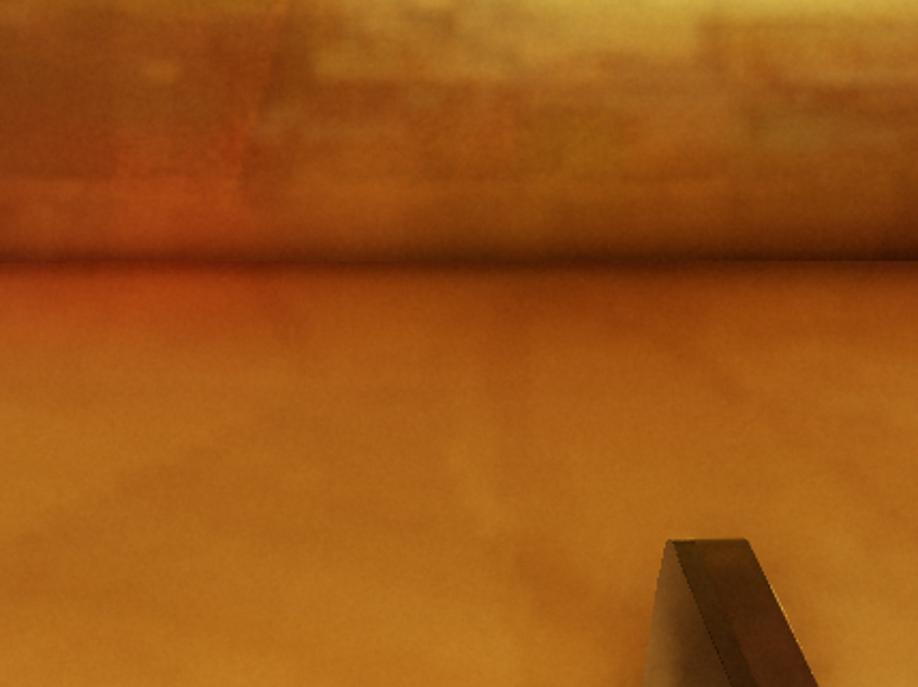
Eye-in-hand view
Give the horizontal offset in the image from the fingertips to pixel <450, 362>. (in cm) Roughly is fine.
That's 3 centimetres to the right.
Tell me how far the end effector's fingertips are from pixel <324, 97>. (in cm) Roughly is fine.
Roughly 8 centimetres.
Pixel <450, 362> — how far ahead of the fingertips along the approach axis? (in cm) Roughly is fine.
It's 5 centimetres.
